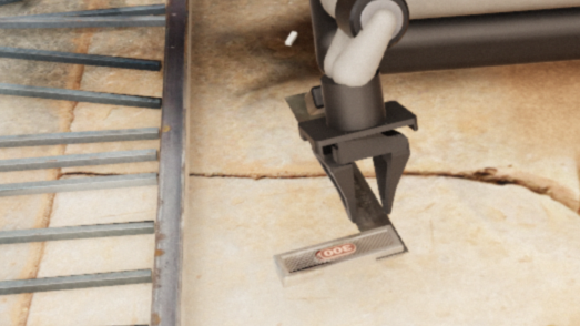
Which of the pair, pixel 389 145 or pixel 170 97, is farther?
pixel 170 97

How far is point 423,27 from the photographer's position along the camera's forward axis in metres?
1.393

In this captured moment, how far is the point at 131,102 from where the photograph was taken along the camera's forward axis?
149.5 centimetres

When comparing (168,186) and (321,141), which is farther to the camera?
(168,186)

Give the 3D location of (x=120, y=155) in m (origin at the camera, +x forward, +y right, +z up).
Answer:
(1.406, -0.200, 0.008)

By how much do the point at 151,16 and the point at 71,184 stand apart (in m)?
0.356

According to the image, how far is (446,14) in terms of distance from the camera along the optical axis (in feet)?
4.562

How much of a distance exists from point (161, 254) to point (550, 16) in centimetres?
53.4

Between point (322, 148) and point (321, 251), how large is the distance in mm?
101

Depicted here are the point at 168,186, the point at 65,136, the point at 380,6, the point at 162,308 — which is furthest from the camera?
the point at 65,136

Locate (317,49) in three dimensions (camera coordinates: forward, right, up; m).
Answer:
(1.409, 0.033, 0.134)

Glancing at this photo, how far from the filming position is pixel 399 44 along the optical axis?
1393mm

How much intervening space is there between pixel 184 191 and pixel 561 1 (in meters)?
0.488

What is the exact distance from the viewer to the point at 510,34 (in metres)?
1.392

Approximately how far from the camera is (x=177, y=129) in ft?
4.625

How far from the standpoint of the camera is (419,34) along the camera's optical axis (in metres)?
1.391

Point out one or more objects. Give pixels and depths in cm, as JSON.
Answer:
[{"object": "grey steel try square", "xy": [322, 257], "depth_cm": 112.2}]

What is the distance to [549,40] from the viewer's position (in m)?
1.397
